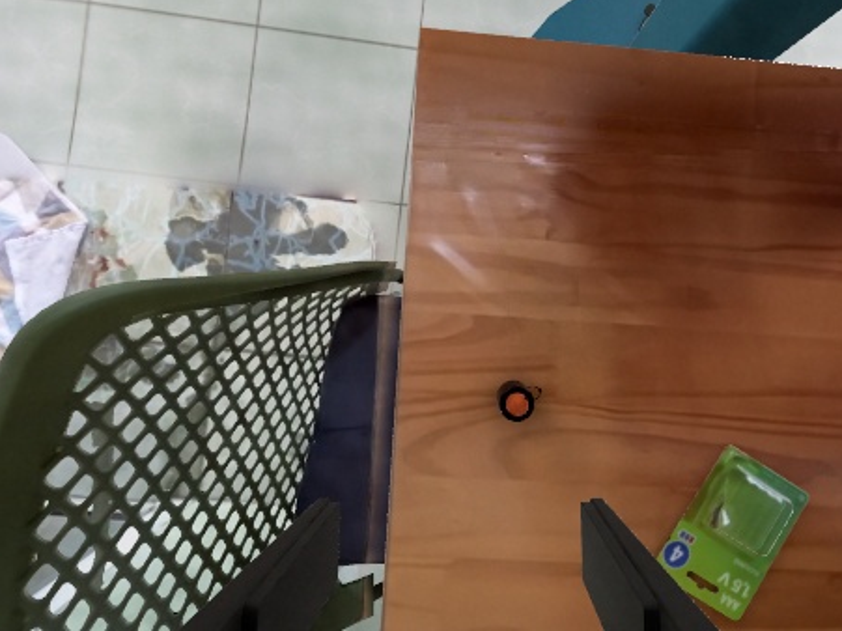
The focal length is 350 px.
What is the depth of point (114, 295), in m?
0.216
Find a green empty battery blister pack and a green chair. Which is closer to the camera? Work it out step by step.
Green empty battery blister pack: at (742, 514), depth ≈ 27.8 cm
Green chair: at (14, 467), depth ≈ 22.7 cm
Compare the depths: 22.7 < 27.8
Closer to the camera: green chair
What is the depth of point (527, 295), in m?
0.284
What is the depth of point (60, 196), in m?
0.966
